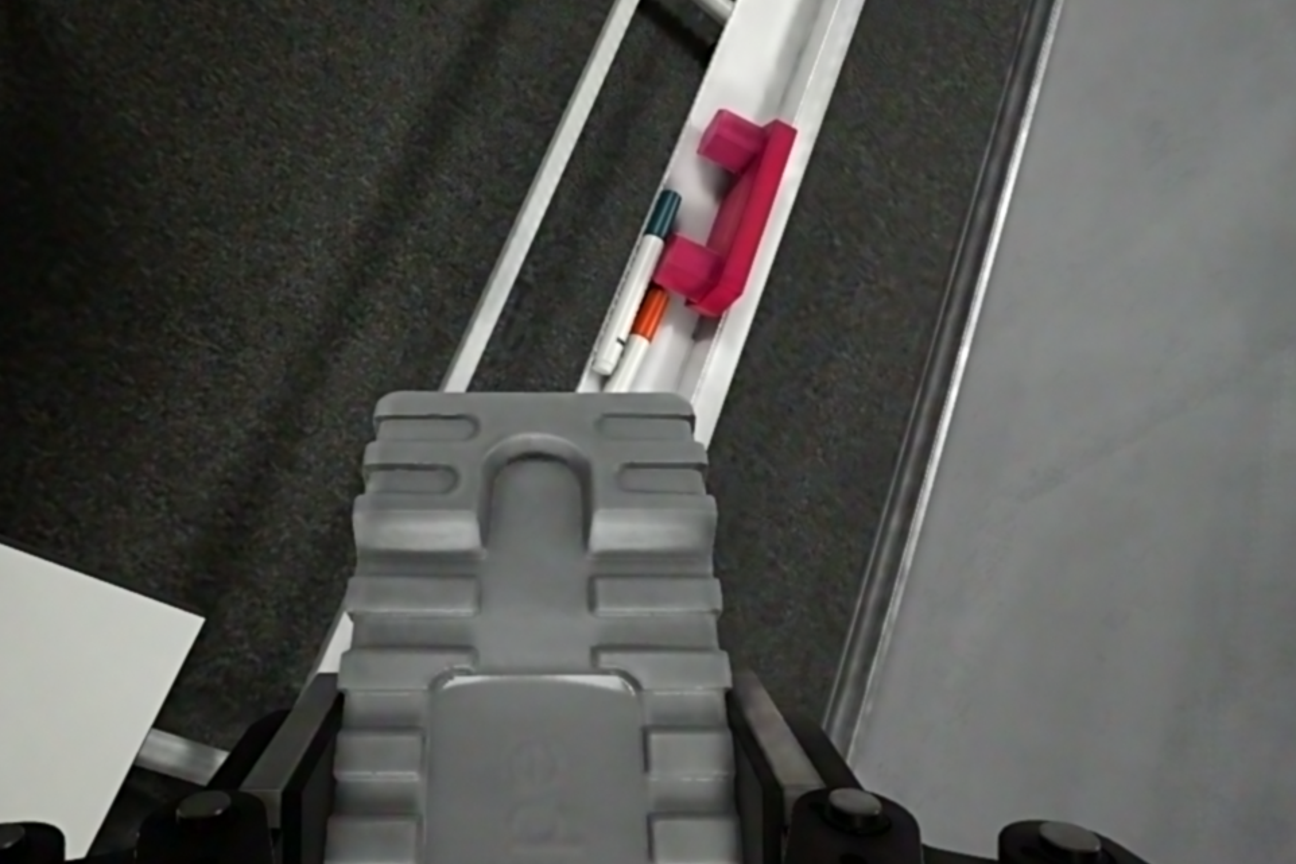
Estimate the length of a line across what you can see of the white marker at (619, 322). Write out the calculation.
Physical span ≈ 10.2 cm
Edges: (599, 373), (656, 236)
Apparent span = √((656 - 599)² + (373 - 236)²) = 148 px
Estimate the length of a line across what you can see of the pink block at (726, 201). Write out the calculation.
Physical span ≈ 13.5 cm
Edges: (688, 308), (755, 124)
Apparent span = √((755 - 688)² + (308 - 124)²) = 196 px
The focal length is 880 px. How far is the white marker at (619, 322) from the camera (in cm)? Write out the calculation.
Distance = focal length × physical span / apparent span = 880 × 10.2 / 148 = 60.6 cm
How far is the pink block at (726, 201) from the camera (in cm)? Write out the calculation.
Distance = focal length × physical span / apparent span = 880 × 13.5 / 196 = 60.6 cm
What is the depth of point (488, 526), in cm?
13.6
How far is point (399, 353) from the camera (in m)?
1.21
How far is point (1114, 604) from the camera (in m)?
0.30
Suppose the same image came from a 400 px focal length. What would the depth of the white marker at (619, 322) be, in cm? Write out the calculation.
Distance = focal length × physical span / apparent span = 400 × 10.2 / 148 = 27.6 cm
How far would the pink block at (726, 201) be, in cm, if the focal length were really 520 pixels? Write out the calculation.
Distance = focal length × physical span / apparent span = 520 × 13.5 / 196 = 35.8 cm
